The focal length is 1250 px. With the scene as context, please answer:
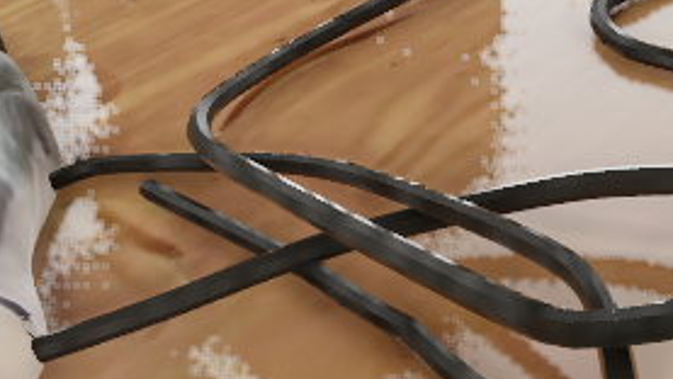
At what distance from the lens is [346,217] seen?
0.280 meters

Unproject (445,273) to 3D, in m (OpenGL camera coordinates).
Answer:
(0.021, -0.016, -0.246)

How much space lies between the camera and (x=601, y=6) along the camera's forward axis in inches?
16.12

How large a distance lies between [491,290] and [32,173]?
0.643 feet

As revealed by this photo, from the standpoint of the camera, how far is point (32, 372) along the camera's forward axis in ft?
1.009

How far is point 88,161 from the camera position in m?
0.399

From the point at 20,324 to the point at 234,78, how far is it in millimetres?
128

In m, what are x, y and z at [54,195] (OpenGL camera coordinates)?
(-0.090, -0.002, -0.395)

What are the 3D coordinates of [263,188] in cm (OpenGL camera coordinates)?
(-1.8, 0.0, -31.3)

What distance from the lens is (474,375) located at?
26.5 centimetres

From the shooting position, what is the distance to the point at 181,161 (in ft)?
1.252

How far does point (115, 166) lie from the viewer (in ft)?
1.296

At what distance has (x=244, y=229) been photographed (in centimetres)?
33.9

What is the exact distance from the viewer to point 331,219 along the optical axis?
0.283m

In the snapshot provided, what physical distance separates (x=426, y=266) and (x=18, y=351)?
114 mm
